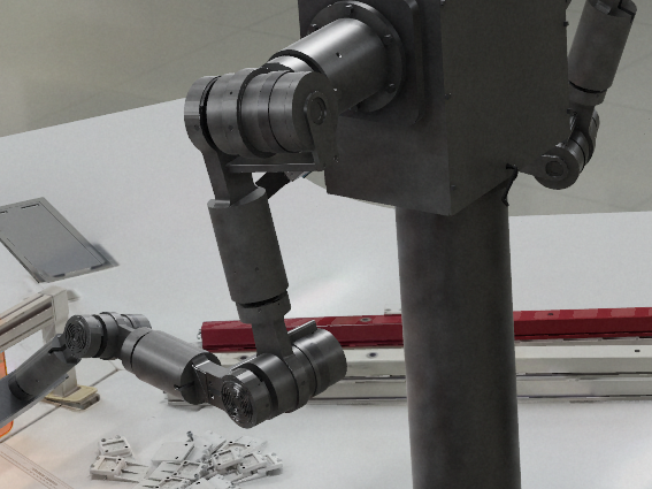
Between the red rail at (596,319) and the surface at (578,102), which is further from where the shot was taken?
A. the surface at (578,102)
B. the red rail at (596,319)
B.
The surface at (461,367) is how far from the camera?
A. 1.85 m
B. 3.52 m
B.
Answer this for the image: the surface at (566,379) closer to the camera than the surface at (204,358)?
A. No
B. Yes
A.
